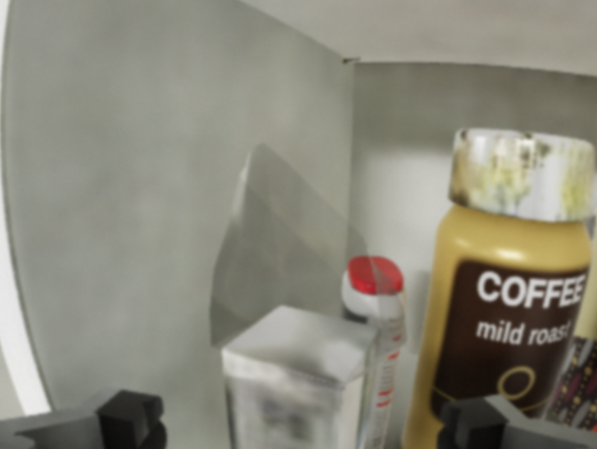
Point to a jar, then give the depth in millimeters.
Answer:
(523,328), 135 millimeters

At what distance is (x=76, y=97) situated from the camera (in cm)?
9.4

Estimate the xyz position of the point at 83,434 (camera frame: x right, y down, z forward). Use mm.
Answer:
(-44, 43, 62)

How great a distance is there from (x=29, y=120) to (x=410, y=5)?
15.5cm

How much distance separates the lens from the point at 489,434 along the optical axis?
2.53 inches

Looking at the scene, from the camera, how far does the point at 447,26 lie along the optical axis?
16.9 centimetres

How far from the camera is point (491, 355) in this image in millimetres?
143

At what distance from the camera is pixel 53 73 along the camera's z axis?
0.085m

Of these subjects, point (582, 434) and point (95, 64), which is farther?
point (95, 64)

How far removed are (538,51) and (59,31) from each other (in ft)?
0.781

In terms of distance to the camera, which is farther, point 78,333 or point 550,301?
point 550,301

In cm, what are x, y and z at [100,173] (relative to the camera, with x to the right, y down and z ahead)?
(-6.1, -1.6, 10.6)

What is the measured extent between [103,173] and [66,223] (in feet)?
0.065

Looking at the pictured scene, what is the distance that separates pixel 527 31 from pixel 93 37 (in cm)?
19.1

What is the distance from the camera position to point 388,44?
222 mm

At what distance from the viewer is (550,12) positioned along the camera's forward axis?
0.399 ft

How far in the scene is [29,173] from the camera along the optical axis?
0.084 m

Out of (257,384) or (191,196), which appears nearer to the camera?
(257,384)
